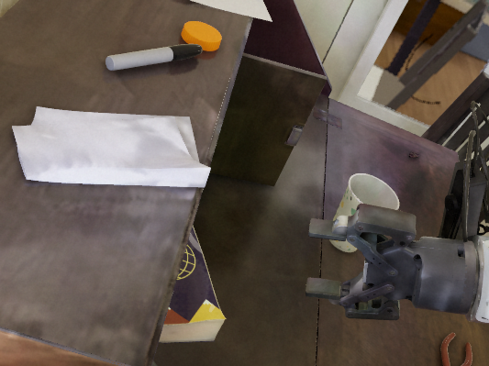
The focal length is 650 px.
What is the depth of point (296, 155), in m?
1.216
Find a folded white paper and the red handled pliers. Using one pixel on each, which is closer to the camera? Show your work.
Folded white paper: pixel (78, 135), depth ≈ 62.4 cm
Red handled pliers: pixel (443, 348), depth ≈ 97.8 cm
Depths: 62.4 < 97.8
Closer to the camera: folded white paper
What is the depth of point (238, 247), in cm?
97.2
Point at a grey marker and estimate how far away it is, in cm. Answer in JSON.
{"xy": [116, 61], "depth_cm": 72.5}
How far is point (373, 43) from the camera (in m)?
1.823
